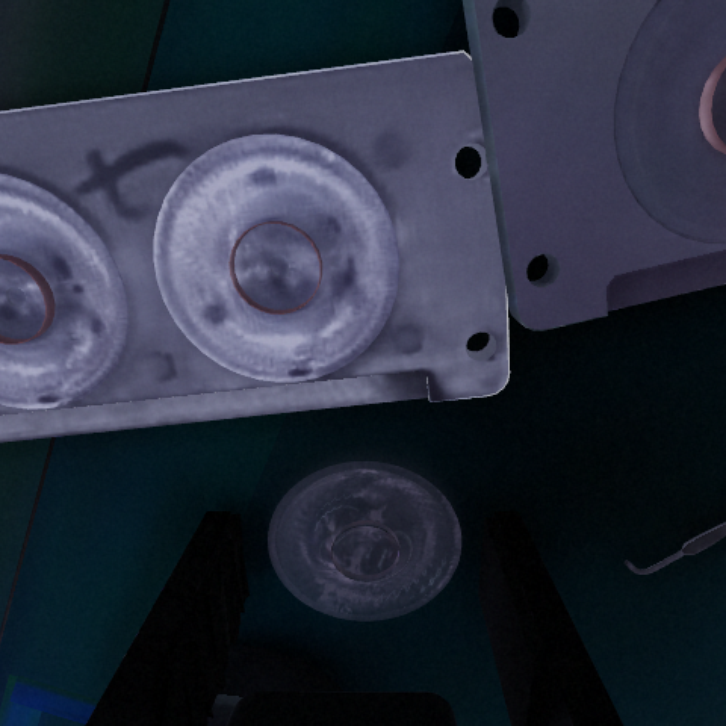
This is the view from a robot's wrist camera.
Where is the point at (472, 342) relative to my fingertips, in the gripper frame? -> 2.8 centimeters right, 6.1 centimeters up, 0.7 centimeters forward
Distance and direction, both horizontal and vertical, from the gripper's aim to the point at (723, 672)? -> 11.7 centimeters right, 5.2 centimeters down
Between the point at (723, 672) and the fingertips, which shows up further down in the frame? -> the point at (723, 672)
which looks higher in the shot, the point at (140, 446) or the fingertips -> the point at (140, 446)
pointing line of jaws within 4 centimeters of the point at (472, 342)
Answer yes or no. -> no
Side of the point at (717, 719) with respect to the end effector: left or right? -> right
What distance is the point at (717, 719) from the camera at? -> 17.2 centimeters
